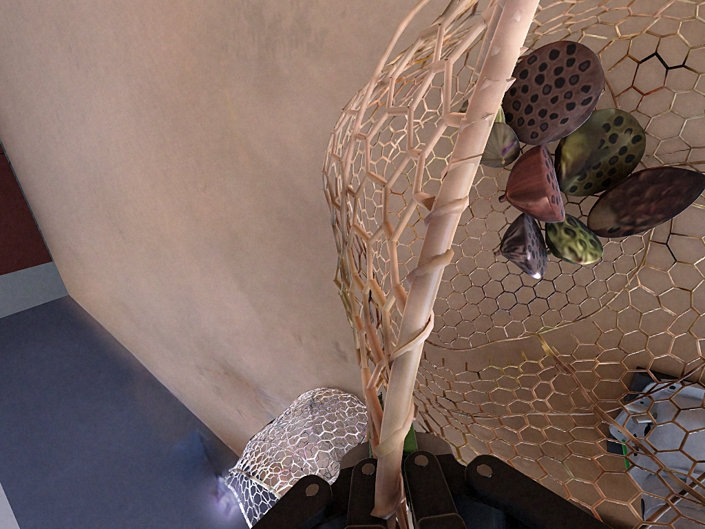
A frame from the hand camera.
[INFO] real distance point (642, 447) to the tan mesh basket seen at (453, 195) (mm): 461
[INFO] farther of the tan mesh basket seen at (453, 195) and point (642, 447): point (642, 447)
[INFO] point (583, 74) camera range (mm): 361
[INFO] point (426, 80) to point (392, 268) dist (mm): 71
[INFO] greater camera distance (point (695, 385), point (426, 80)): point (695, 385)
